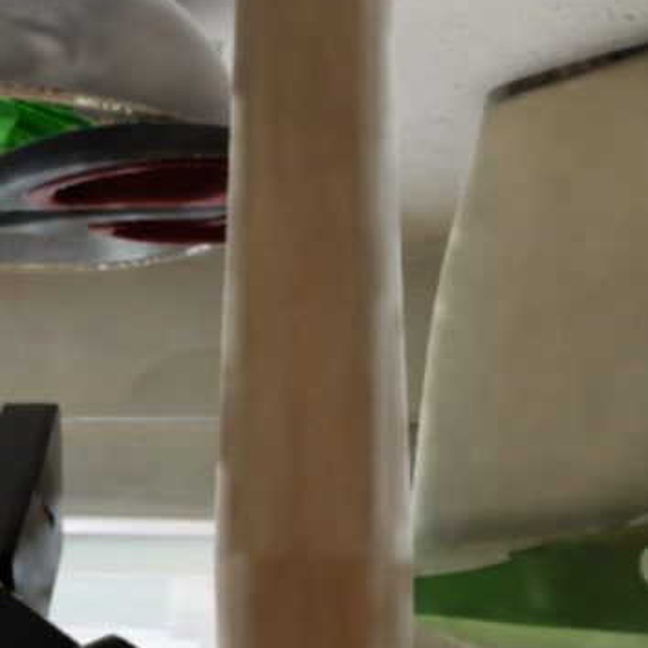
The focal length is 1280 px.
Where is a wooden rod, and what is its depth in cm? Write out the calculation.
Position in the image: (299, 573)
Edge pixels: (225, 285), (402, 285)
Size in the image = 402 − 225 = 177 px
Physical size ≈ 3.5 cm
Depth = focal length × physical size / size in the image = 1280 × 3.5 / 177 = 25.3 cm
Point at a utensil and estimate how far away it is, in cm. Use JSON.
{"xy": [163, 182], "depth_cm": 39.1}
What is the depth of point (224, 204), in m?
0.390
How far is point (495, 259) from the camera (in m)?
0.498
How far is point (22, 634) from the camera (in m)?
0.107
